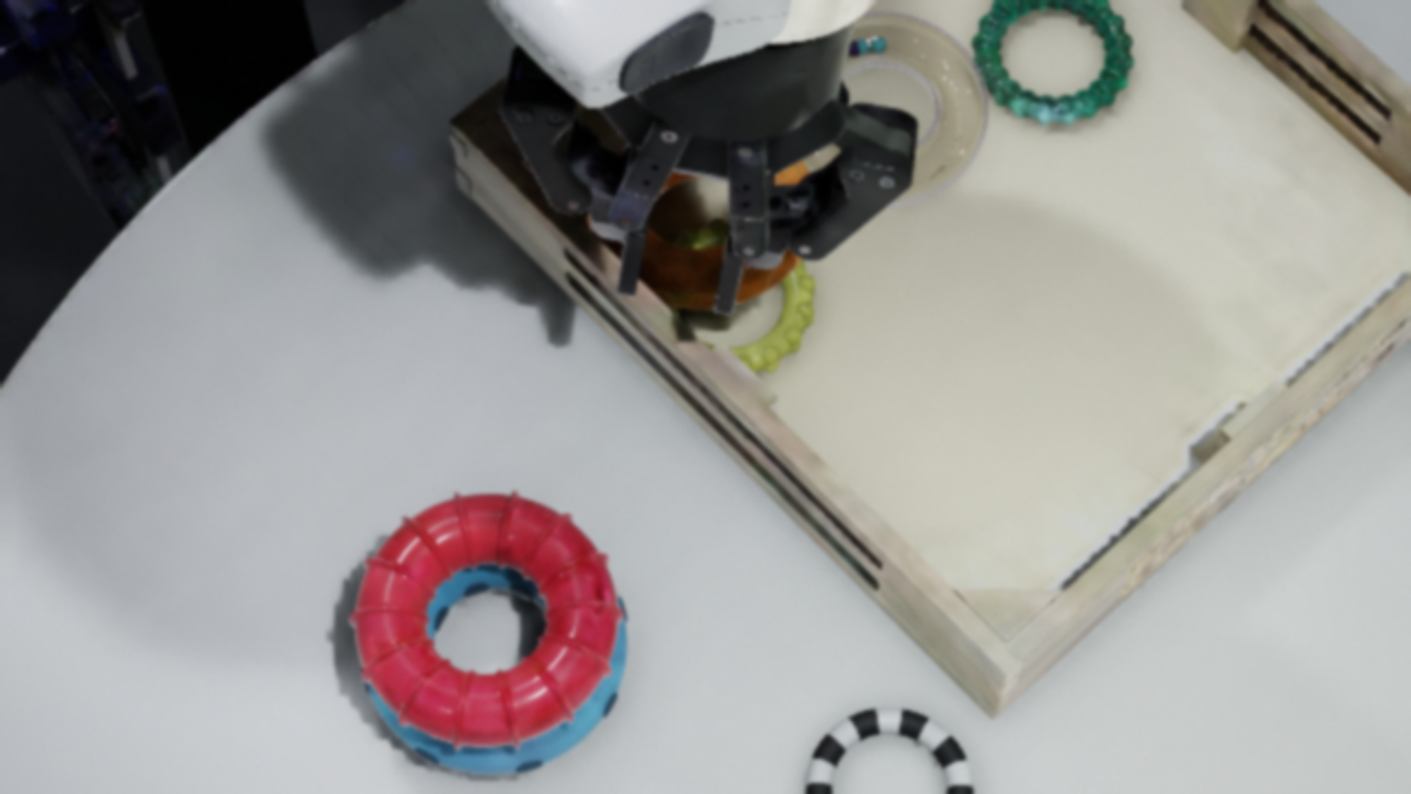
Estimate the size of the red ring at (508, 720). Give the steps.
True size ≈ 9.7 cm
Edges: (361, 677), (608, 564)
Apparent size = √((608 - 361)² + (677 - 564)²) = 272 px
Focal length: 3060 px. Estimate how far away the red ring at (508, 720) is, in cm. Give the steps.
Depth = focal length × true size / apparent size = 3060 × 9.7 / 272 = 109.1 cm
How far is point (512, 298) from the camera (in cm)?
119.9
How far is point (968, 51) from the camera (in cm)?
124.1
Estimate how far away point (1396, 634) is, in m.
1.144
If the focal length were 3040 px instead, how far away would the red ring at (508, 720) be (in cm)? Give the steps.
Depth = focal length × true size / apparent size = 3040 × 9.7 / 272 = 108.4 cm
